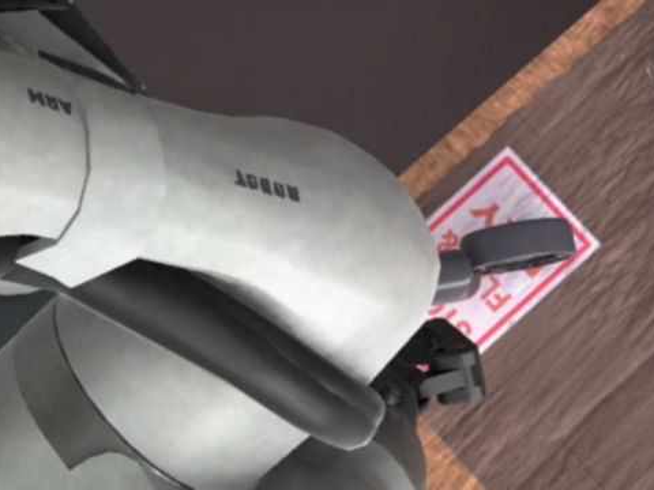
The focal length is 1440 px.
Query: Assess if the dark grey housing tube @ [537, 240] is at a larger distance from the camera than the point at [81, 301]. Return a boolean.
Result: True
Query: How far away from the viewer does the point at [63, 200] sit? Give it in centimetres.
Result: It's roughly 37.6 cm from the lens.
Query: Work out how far the point at [267, 345] is from the camera's viewpoint. Give it in centimetres.
Result: 43.3 cm, roughly.
Query: What depth would a depth sensor at the camera report for the point at [594, 430]? Give it in centimetres.
Result: Estimated at 82.9 cm.
Query: Is the distance from the camera to the point at [469, 144] greater than the distance to the point at [76, 262]? Return a boolean.
Result: True
Query: Could you estimate how far the point at [179, 226] is from the camera? Give it in centimetres.
Result: It's 40.5 cm away.
Query: If I drew a straight line from the point at [594, 430] to the point at [469, 144], how long would it be? Give it in centimetres.
Result: Estimated: 18.4 cm.
